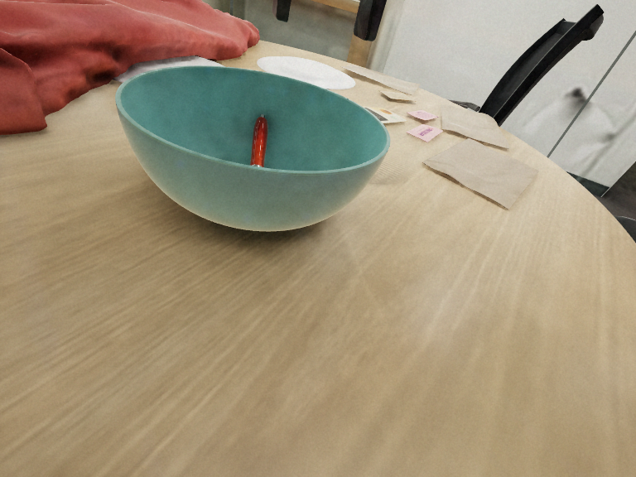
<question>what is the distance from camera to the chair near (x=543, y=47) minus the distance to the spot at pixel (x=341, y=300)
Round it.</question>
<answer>73 cm</answer>
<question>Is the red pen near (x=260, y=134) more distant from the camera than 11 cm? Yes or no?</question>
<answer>yes</answer>
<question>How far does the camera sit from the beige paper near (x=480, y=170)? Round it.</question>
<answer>38 cm</answer>
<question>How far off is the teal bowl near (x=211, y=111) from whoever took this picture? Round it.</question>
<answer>26 cm</answer>
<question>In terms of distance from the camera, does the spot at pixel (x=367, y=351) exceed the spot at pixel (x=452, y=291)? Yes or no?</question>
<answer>no</answer>
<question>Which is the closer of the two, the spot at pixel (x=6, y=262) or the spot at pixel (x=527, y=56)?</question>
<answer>the spot at pixel (x=6, y=262)</answer>
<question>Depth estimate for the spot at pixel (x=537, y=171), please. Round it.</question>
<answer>41 cm</answer>
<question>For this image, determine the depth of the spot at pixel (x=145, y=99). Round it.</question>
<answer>21 cm</answer>
